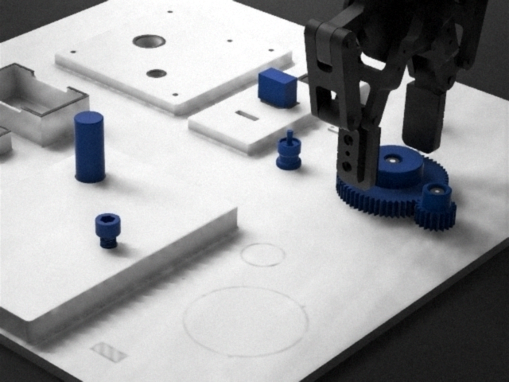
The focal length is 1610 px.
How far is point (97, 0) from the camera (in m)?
1.145
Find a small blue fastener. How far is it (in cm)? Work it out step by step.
Position in the image: (106, 222)
Endpoints: (107, 213), (107, 249)
Size in the image = 249 - 213 = 36 px
Physical size ≈ 1.8 cm
Depth = focal length · physical size / size in the image = 1610 · 1.8 / 36 = 80.5 cm
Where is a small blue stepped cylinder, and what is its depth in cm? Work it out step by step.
Position in the image: (291, 161)
Endpoints: (288, 129), (288, 170)
Size in the image = 170 - 129 = 41 px
Physical size ≈ 2.3 cm
Depth = focal length · physical size / size in the image = 1610 · 2.3 / 41 = 90.3 cm
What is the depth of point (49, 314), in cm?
76.6
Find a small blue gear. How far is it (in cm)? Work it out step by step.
Position in the image: (433, 216)
Endpoints: (433, 229), (437, 182)
Size in the image = √((437 - 433)² + (229 - 182)²) = 47 px
Physical size ≈ 2.5 cm
Depth = focal length · physical size / size in the image = 1610 · 2.5 / 47 = 85.6 cm
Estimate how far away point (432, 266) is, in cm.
83.4
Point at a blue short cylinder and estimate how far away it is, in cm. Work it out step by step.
Position in the image: (90, 138)
Endpoints: (88, 110), (90, 183)
Size in the image = √((90 - 88)² + (183 - 110)²) = 73 px
Physical size ≈ 4.0 cm
Depth = focal length · physical size / size in the image = 1610 · 4.0 / 73 = 88.2 cm
